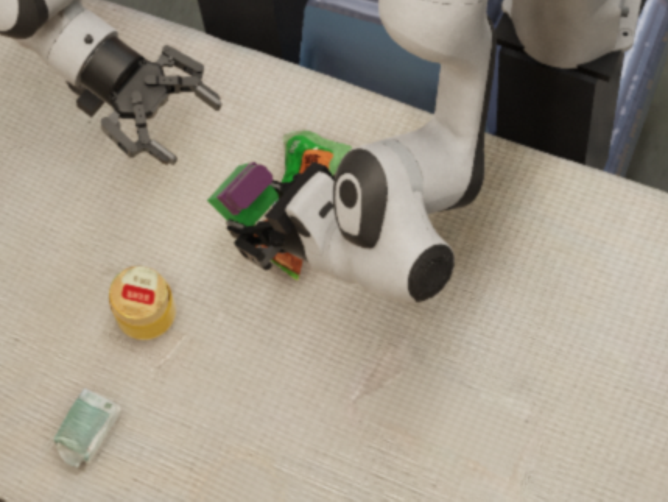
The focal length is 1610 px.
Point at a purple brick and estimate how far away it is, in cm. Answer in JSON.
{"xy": [243, 197], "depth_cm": 196.9}
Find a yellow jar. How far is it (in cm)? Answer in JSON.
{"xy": [165, 321], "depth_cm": 207.0}
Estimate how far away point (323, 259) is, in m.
1.862
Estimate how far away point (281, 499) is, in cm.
197.0
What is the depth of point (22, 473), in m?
2.030
